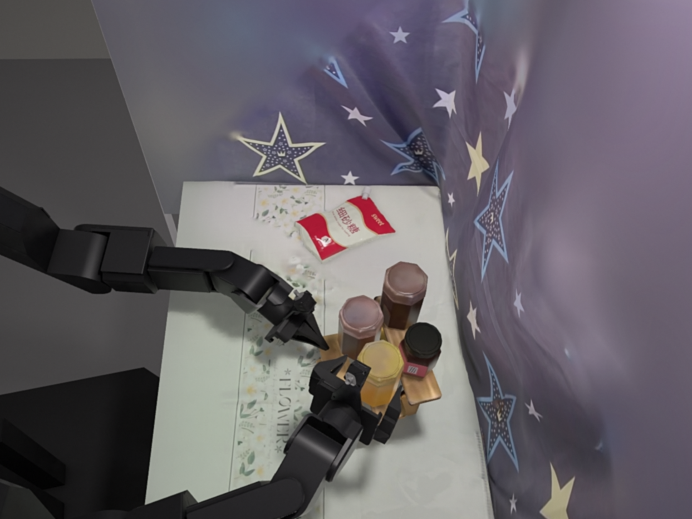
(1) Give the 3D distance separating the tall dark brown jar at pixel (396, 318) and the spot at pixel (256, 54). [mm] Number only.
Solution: 555
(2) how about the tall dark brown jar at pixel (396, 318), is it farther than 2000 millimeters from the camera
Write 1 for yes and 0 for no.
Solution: 0
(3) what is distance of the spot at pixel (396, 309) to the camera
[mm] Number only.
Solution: 909
